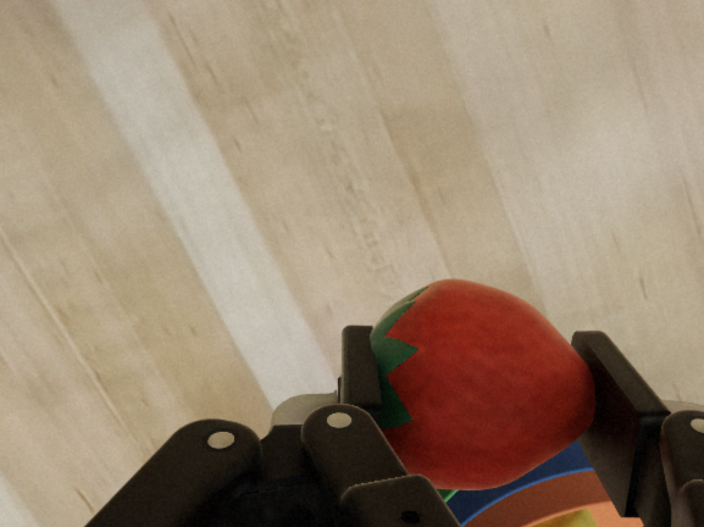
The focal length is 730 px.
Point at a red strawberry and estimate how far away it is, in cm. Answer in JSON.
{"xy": [441, 376], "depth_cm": 13.4}
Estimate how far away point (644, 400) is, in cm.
13.0
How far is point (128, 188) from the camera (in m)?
0.24
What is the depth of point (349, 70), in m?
0.23
